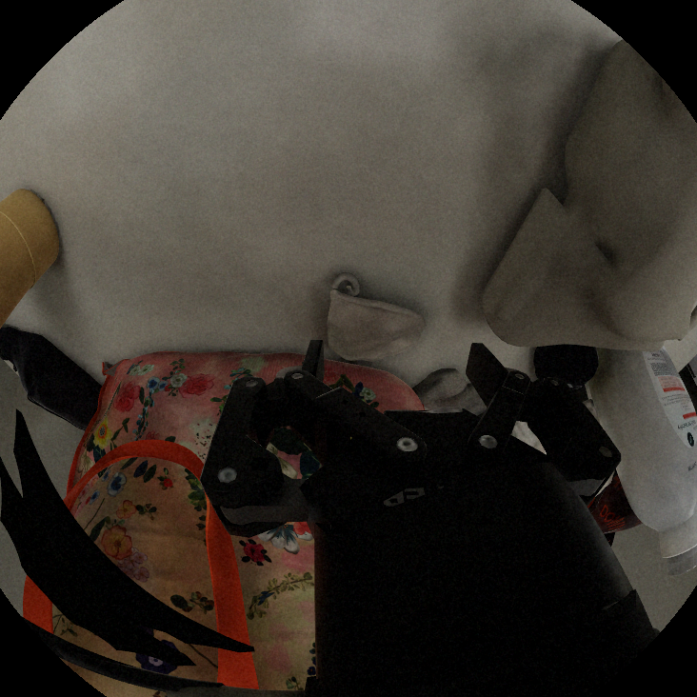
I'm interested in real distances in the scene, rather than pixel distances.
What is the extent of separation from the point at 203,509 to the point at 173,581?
0.204 ft

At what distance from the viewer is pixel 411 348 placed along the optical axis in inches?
11.07

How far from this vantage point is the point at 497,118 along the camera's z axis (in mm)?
116

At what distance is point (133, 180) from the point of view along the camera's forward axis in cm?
14.0

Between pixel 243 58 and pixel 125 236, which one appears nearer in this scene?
pixel 243 58

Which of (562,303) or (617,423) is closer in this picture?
(562,303)

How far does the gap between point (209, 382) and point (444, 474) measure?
218 mm

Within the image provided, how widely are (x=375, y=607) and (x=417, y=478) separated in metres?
0.04

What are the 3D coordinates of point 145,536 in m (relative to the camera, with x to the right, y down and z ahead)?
(-0.141, 0.130, 0.135)

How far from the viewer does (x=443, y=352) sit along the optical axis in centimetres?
28.5

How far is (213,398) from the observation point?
0.21 m

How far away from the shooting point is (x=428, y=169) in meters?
0.15

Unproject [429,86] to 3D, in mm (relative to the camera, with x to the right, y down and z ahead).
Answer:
(45, -144, 108)

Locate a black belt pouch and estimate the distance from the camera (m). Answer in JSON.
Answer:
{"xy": [60, 382], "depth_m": 0.278}

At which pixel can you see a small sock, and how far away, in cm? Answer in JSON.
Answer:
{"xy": [366, 319], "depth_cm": 22.0}

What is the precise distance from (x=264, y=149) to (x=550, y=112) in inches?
7.08

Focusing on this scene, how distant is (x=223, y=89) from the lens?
0.11m

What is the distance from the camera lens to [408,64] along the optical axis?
0.323ft
